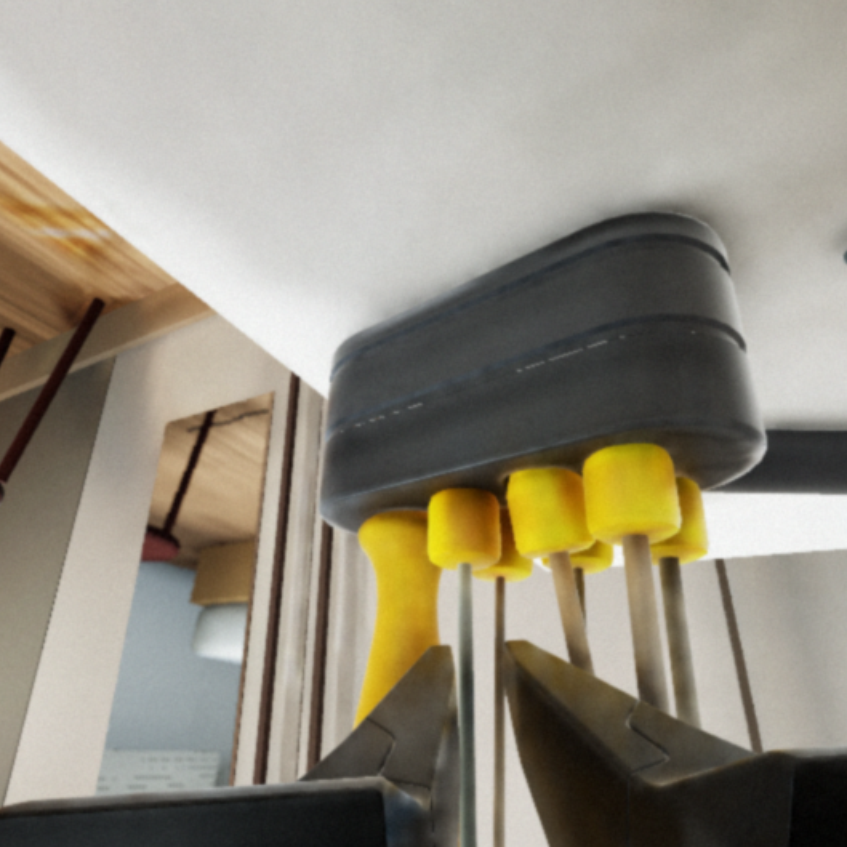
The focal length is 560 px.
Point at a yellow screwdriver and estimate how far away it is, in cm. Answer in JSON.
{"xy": [465, 530], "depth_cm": 11.3}
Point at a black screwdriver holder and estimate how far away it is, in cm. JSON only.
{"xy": [606, 303], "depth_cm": 9.9}
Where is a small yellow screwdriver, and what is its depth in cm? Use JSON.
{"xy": [634, 482], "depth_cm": 9.3}
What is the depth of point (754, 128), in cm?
8.9
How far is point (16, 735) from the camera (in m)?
0.909
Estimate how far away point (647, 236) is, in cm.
10.1
